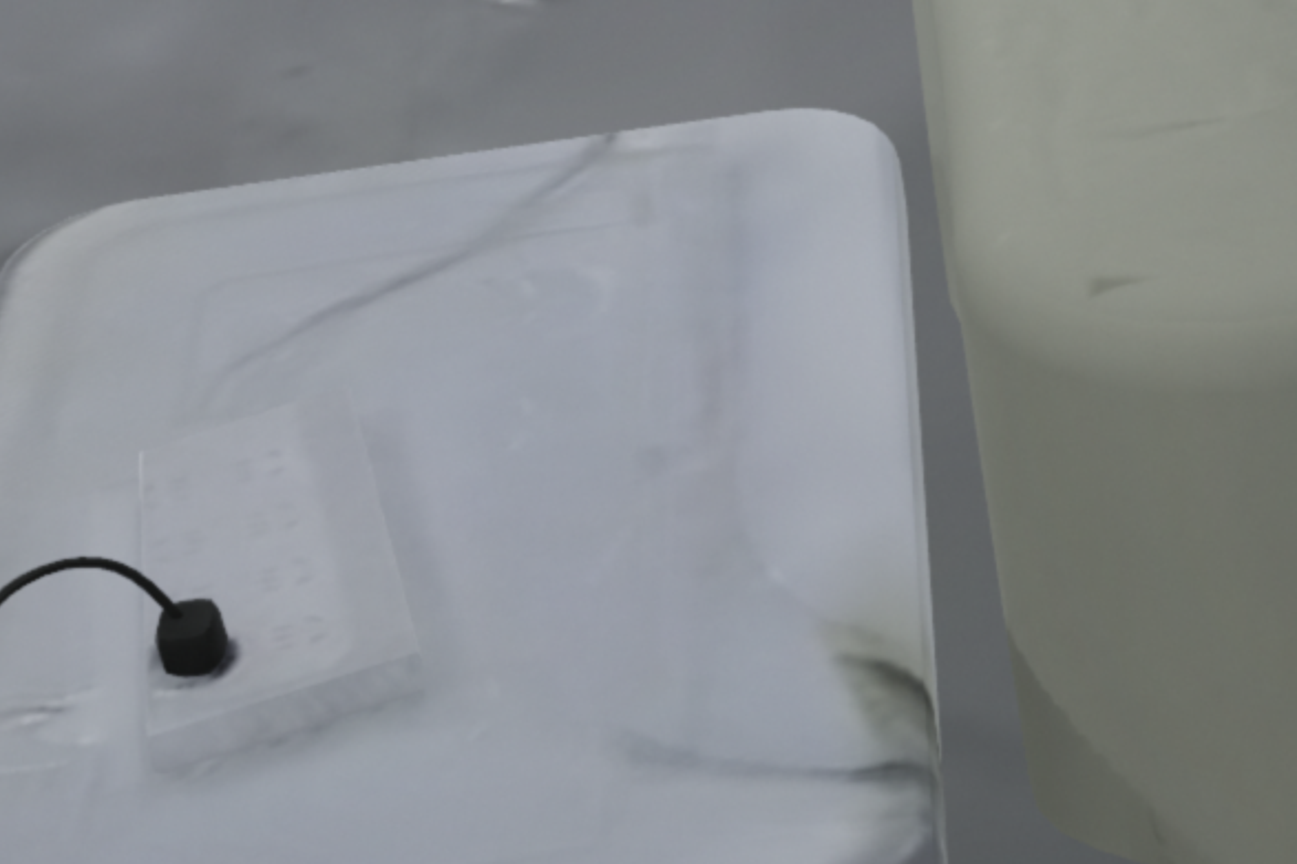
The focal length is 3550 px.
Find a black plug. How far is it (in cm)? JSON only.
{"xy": [202, 639], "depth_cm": 133.5}
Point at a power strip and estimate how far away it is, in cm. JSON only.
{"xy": [294, 487], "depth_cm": 144.8}
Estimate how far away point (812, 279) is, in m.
1.557
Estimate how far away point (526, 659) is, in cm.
136.0
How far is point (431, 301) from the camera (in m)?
1.598
